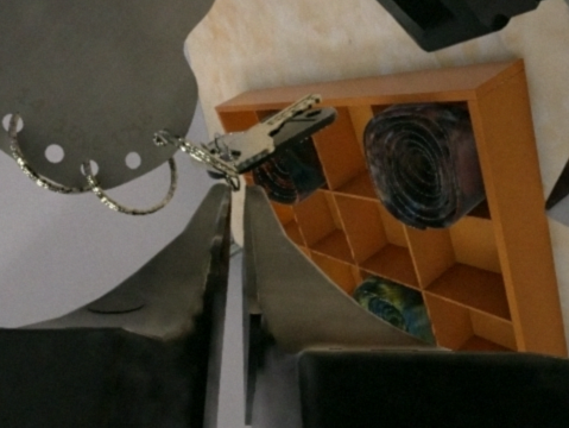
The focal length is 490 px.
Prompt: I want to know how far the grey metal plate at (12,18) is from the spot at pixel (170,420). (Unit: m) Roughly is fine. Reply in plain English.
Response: That's roughly 0.09 meters.

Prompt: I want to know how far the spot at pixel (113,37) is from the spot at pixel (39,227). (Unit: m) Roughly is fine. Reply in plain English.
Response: That's roughly 0.67 meters.

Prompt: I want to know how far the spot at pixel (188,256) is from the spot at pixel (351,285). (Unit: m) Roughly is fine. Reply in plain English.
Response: That's roughly 0.54 meters.

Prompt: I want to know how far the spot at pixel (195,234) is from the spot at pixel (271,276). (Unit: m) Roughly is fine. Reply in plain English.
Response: That's roughly 0.02 meters.

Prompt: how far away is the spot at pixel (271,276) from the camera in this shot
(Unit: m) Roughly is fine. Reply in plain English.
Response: It's 0.09 meters away.

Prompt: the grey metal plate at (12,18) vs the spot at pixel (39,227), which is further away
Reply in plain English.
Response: The spot at pixel (39,227), by depth.

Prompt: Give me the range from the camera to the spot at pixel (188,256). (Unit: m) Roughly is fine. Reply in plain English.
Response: It's about 0.09 meters away.

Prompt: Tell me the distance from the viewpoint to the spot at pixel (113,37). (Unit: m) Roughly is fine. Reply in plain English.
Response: I'd estimate 0.11 meters.

